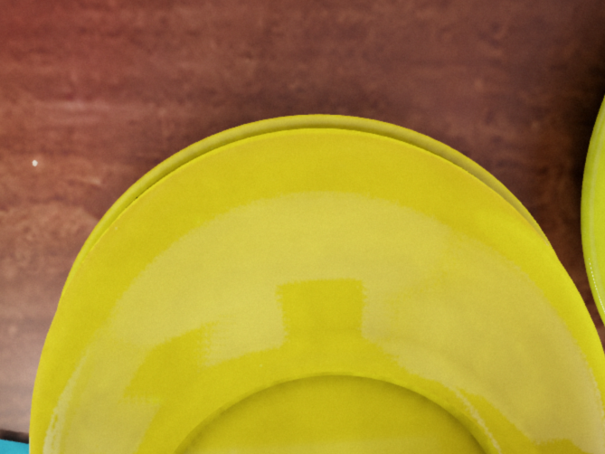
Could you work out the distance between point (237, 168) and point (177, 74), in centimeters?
They're about 7.2 cm apart.
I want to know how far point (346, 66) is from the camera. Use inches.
Roughly 5.7 in from the viewpoint.
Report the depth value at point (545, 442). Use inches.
The camera is 2.9 in from point (545, 442).
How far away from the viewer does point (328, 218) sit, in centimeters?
Somewhere near 7.3 cm.
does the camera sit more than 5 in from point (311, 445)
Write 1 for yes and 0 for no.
0
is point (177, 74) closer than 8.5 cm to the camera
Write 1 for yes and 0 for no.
0
